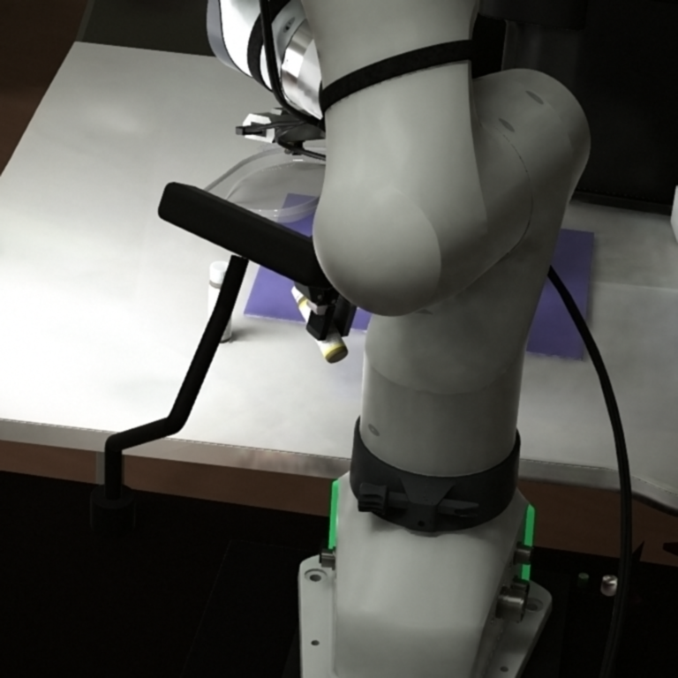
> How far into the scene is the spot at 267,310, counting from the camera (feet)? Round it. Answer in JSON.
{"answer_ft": 7}
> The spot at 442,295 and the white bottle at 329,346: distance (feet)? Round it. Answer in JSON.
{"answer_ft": 2}
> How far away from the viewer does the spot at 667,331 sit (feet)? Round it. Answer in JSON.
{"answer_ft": 7}
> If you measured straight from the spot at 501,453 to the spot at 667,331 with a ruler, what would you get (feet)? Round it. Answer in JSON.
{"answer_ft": 2}
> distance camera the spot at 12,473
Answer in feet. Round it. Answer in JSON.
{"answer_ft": 6}
